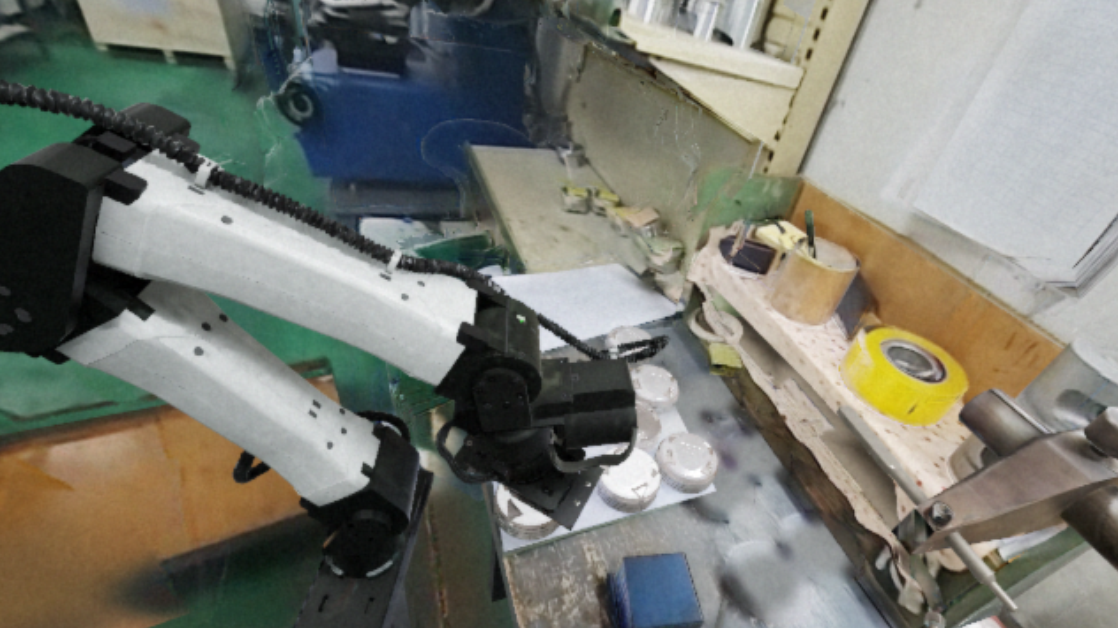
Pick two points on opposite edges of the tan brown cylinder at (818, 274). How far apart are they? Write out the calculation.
Physical size ≈ 13.4 cm
Edges: (798, 325), (832, 240)
Size in the image = sqrt((832 - 798)^2 + (325 - 240)^2) = 92 px
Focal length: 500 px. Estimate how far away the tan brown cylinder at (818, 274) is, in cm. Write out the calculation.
Distance from the camera = focal length * physical size / size in the image = 500 * 13.4 / 92 = 72.8 cm
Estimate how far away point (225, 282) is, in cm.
27.0
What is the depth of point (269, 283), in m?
0.275
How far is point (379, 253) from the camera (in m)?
0.293
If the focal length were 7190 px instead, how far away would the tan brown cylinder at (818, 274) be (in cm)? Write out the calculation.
Distance from the camera = focal length * physical size / size in the image = 7190 * 13.4 / 92 = 1047.2 cm
